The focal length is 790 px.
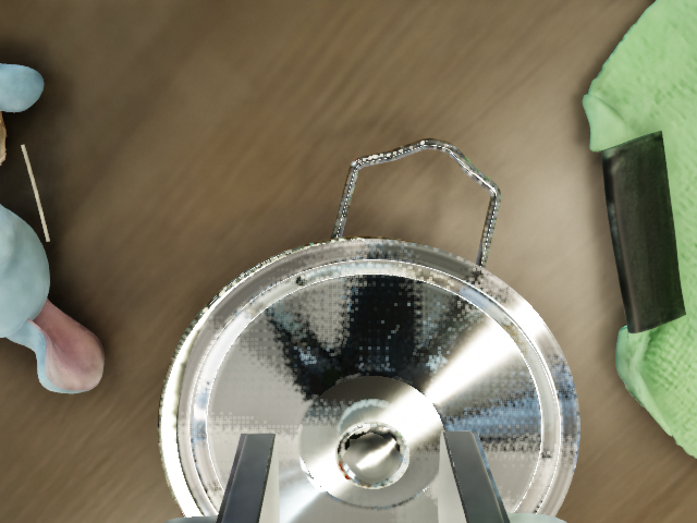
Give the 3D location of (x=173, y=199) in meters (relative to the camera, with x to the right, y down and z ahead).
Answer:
(-0.046, -0.016, 0.207)

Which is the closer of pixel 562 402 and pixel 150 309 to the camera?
pixel 562 402

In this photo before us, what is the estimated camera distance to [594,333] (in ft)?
0.709

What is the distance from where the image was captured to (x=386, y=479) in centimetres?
18.1

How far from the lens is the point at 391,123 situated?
7.95 inches

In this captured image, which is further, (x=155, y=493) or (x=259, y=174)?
(x=155, y=493)

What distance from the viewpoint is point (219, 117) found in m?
0.202

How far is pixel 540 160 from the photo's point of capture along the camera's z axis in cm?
20.4

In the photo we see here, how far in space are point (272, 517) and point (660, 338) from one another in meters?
0.119

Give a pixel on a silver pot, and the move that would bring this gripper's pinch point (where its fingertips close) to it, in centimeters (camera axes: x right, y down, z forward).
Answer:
(184, 351), offset (-4.1, -2.3, 2.2)

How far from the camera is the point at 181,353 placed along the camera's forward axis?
0.607ft

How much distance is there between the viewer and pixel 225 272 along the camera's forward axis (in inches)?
8.35

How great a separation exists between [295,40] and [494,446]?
0.363ft

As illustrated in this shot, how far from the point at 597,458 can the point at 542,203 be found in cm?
7.7

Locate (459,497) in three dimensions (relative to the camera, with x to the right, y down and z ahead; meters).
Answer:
(0.019, 0.040, 0.134)

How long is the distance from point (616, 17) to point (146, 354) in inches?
5.97

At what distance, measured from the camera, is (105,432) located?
224 mm

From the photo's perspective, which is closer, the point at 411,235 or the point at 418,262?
the point at 418,262
